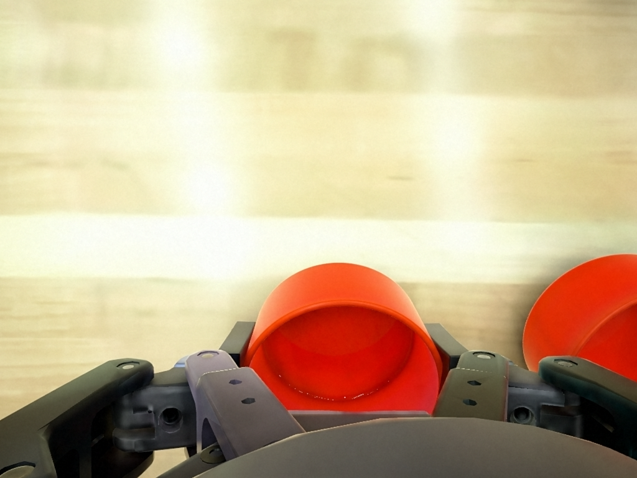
Operator: What's the distance to the spot at column 205, row 348 from the camera position? Say it as you would aloud.
Robot: Nineteen centimetres.
Operator: Tell me how far into the scene the spot at column 340, row 56 sits, measured from the camera. Say it as you would aloud.
Robot: Eighteen centimetres.
Operator: What's the distance to the spot at column 172, row 234 from the camera position? Say it as you would aloud.
Robot: Nineteen centimetres.
Operator: Please determine how far apart the spot at column 359, row 104 and the spot at column 172, row 234 are. Say it as you would aloud.
Robot: Ten centimetres.
